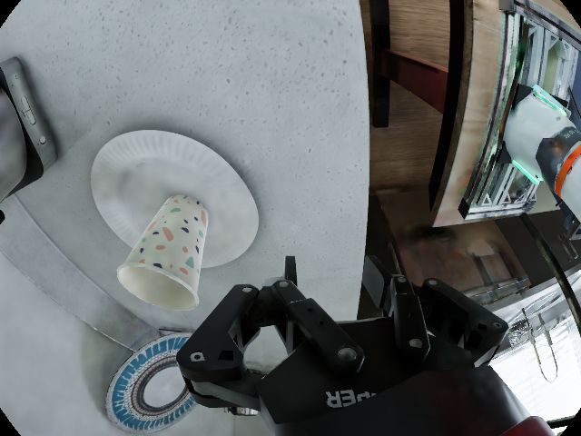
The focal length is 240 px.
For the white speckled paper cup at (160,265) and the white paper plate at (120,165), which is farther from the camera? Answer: the white paper plate
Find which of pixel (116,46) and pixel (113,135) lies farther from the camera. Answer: pixel (113,135)
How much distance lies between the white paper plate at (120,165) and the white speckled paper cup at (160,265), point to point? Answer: 13.2 cm
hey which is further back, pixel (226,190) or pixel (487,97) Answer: pixel (487,97)
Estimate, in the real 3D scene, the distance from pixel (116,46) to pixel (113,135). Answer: 9.9 cm
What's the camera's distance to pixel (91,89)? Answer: 16.0 cm
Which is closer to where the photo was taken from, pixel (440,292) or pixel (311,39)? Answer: pixel (440,292)
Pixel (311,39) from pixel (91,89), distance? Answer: 22.3 cm
